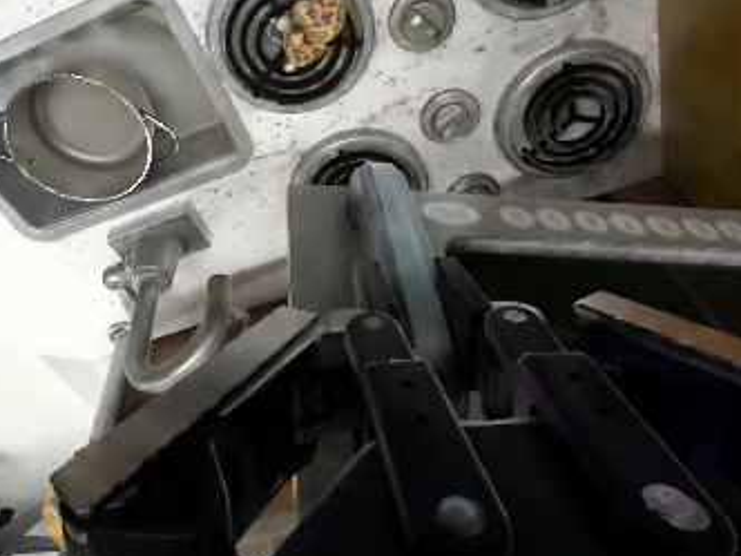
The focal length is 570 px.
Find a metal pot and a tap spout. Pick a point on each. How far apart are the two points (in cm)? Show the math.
Metal pot: pixel (68, 141), depth ≈ 58.2 cm
Tap spout: pixel (141, 333), depth ≈ 46.4 cm
Difference in the image plane ≈ 19.9 cm
Depth difference = 58.2 - 46.4 = 11.8 cm
Distance = √(difference in the image plane² + depth difference²) = √(19.9² + 11.8²) = 23.1 cm
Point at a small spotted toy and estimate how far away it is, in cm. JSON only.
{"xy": [324, 10], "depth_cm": 39.3}
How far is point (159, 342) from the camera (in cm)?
66.0
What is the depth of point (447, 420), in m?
0.085
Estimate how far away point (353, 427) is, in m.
0.123
